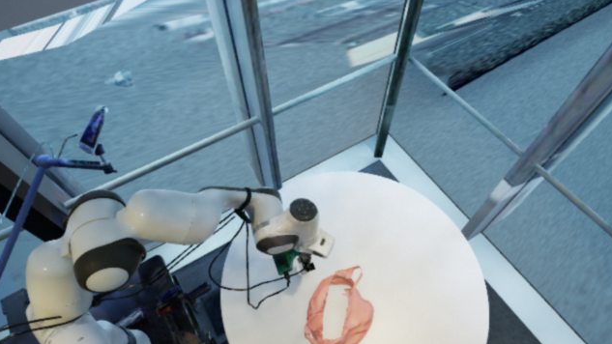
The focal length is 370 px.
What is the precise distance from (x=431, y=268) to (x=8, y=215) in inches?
63.37

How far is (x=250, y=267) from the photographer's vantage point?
4.343ft

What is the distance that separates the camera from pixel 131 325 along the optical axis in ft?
4.050

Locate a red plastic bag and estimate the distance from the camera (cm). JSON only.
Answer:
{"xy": [363, 313], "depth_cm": 118.4}

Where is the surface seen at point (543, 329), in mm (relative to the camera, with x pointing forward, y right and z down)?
(2183, 1386, 915)

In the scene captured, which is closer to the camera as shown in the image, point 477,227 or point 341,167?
point 477,227

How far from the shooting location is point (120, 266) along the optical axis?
2.205 feet

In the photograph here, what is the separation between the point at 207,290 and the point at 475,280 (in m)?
0.954

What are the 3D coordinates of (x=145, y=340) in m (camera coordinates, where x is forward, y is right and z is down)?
(1.162, -0.499, 0.524)

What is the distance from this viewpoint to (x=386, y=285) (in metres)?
1.289

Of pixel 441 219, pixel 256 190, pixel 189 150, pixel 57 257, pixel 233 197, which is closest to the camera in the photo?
pixel 57 257

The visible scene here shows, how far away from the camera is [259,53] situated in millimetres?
1518

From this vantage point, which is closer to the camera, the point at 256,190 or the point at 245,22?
the point at 256,190

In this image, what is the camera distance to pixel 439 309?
124.5 cm

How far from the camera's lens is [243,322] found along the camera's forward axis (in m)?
1.219

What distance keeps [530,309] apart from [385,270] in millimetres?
1487

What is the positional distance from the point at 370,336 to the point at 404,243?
35.3cm

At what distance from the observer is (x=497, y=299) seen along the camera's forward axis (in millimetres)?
2290
